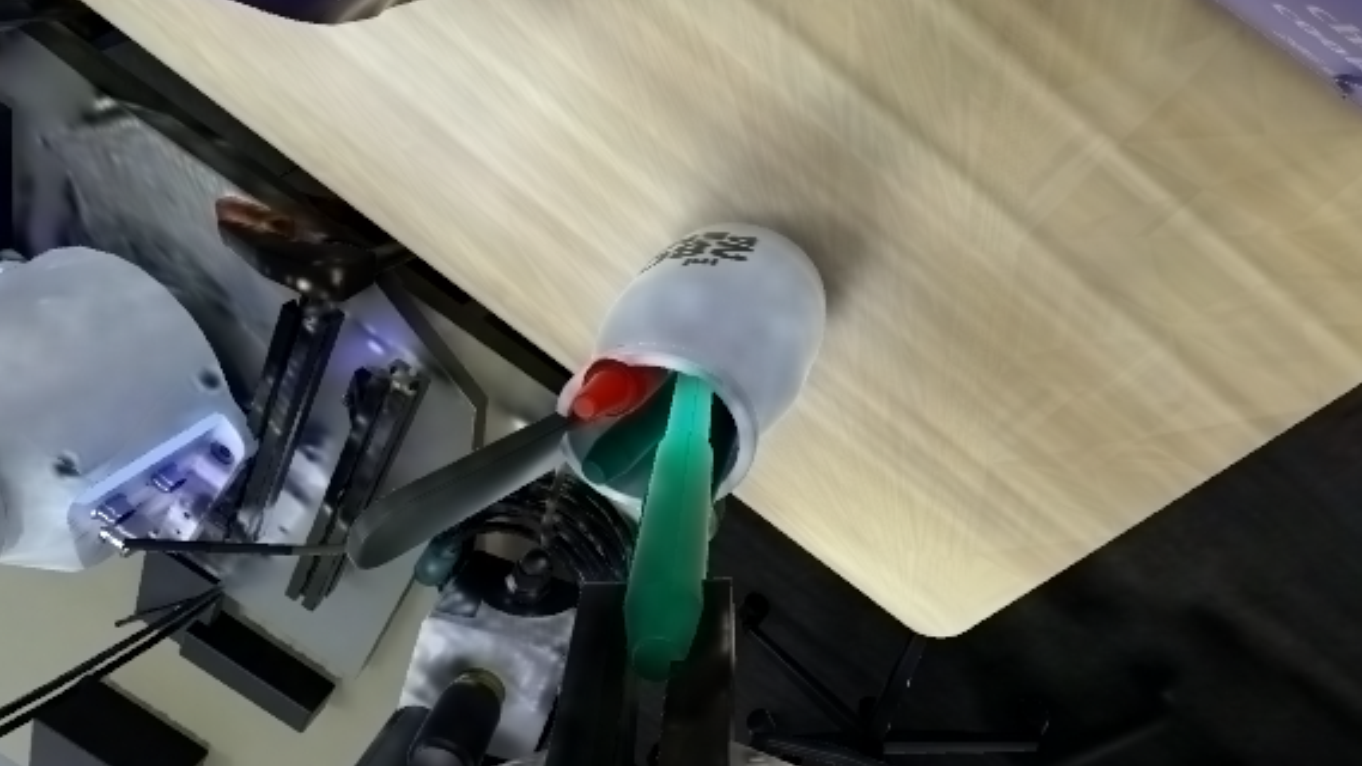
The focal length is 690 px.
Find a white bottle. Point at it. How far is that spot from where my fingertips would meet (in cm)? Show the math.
Where the fingertips would meet: pixel (664, 619), depth ≈ 10.2 cm
White bottle: pixel (764, 333), depth ≈ 19.0 cm
Ahead = object depth - fingertip depth = 19.0 - 10.2 = 8.8 cm
Right of the fingertips ≈ 2.0 cm
Down from the fingertips ≈ -4.3 cm
Distance = √(ahead² + right² + down²) = √(8.8² + 2.0² + (-4.3)²) = 10.0 cm
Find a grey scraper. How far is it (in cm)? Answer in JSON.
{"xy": [455, 503], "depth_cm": 16.3}
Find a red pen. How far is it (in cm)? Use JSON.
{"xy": [602, 381], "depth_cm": 16.1}
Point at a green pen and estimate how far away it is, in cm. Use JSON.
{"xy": [664, 606], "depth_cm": 8.8}
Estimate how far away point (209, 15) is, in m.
0.271
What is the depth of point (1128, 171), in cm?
21.5
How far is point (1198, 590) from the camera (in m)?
1.240
